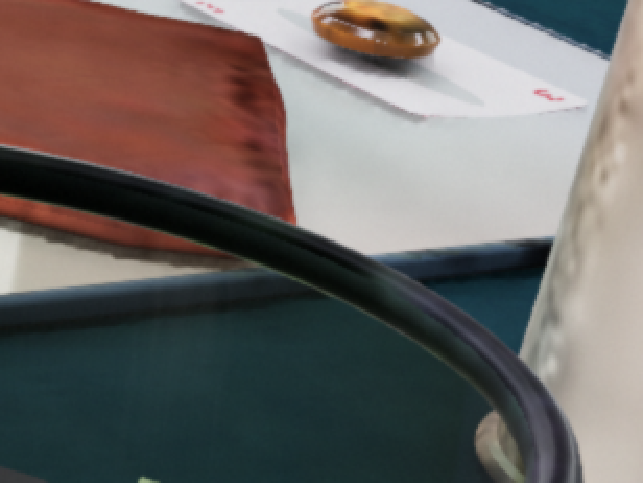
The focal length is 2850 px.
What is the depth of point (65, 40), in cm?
56.6
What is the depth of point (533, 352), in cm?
44.2
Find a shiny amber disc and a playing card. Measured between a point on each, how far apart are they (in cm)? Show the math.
Shiny amber disc: at (389, 26), depth ≈ 65.0 cm
Playing card: at (481, 74), depth ≈ 66.6 cm
Offset in the image plane ≈ 2.3 cm
Depth offset = 66.6 - 65.0 = 1.6 cm
Total distance = √(offset in the image plane² + depth offset²) = √(2.3² + 1.6²) = 2.8 cm
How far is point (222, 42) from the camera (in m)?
0.597
